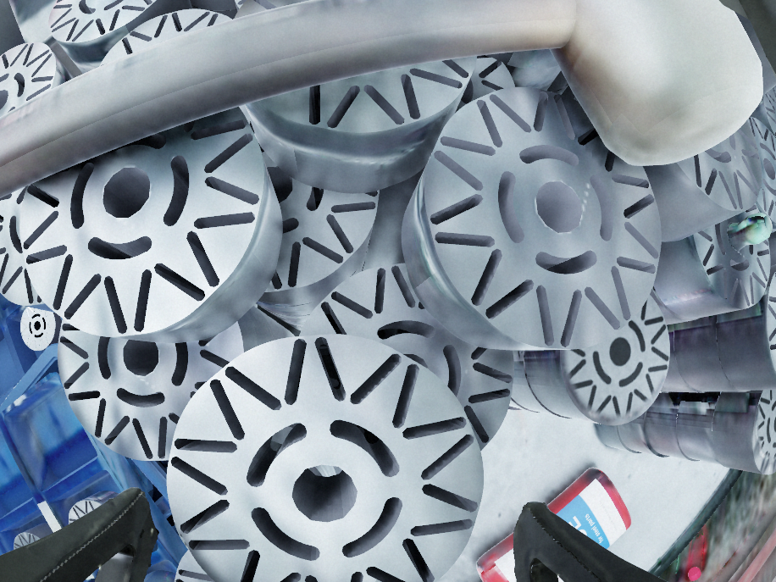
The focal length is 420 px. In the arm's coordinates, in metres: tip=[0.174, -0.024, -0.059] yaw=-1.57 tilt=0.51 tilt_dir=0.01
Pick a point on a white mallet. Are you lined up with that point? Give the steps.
White mallet: pixel (598, 28)
Where the gripper would land: (335, 482)
Gap right in the image ≈ 0.056 m
Gap up in the image ≈ 0.112 m
Image right, in the arm's axes = (cos(yaw), sin(yaw)) = (cos(-1.57), sin(-1.57)) = (0.001, -1.000)
Image up, in the arm's axes = (-sin(yaw), cos(yaw)) = (1.000, 0.001)
Move = gap right × image right + gap up × image up = 0.056 × (0.001, -1.000) + 0.112 × (1.000, 0.001) = (0.112, -0.056) m
Goal = tip + move = (0.174, -0.024) + (0.112, -0.056) = (0.286, -0.080) m
Distance to move = √(0.112² + (-0.056)²) = 0.125 m
Lined up (within 0.02 m)? 0.125 ≥ 0.02, so no
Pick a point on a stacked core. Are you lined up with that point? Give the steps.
Stacked core: pixel (701, 376)
Where the gripper would land: (335, 482)
Gap right in the image ≈ 0.231 m
Gap up in the image ≈ 0.020 m
Image right, in the arm's axes = (cos(yaw), sin(yaw)) = (cos(-1.57), sin(-1.57)) = (0.001, -1.000)
Image up, in the arm's axes = (-sin(yaw), cos(yaw)) = (1.000, 0.001)
Move = gap right × image right + gap up × image up = 0.231 × (0.001, -1.000) + 0.020 × (1.000, 0.001) = (0.020, -0.231) m
Goal = tip + move = (0.174, -0.024) + (0.020, -0.231) = (0.194, -0.255) m
Distance to move = √(0.020² + (-0.231)²) = 0.232 m
Lined up (within 0.02 m)? 0.232 ≥ 0.02, so no
